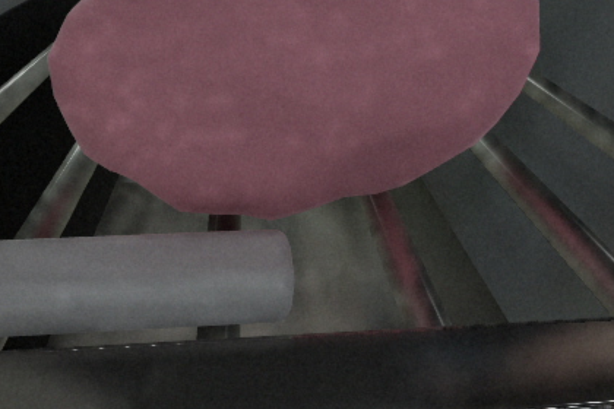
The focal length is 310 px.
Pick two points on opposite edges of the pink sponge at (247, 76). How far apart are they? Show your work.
True size ~ 12.2 cm
Edge pixels: (49, 71), (523, 85)
Apparent size = sqrt((523 - 49)**2 + (85 - 71)**2) = 474 px
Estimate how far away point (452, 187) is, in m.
0.407
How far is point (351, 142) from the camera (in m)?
0.077
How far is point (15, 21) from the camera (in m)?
0.241
